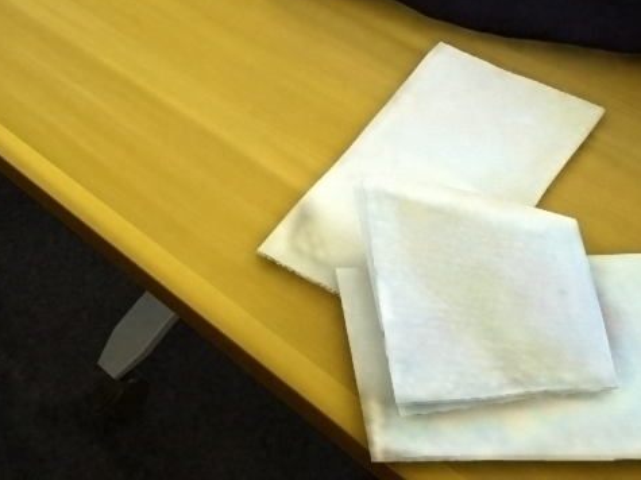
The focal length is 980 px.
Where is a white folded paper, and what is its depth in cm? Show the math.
Pixel: (451, 331)
Endpoints: (375, 302), (586, 259)
Span in pixels = √((586 − 375)² + (302 − 259)²) = 215 px
Actual span ≈ 11.2 cm
Distance = focal length × actual span ÷ span in pixels = 980 × 11.2 ÷ 215 = 51.1 cm
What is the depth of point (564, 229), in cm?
50.1
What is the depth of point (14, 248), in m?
1.560
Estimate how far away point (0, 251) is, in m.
1.560
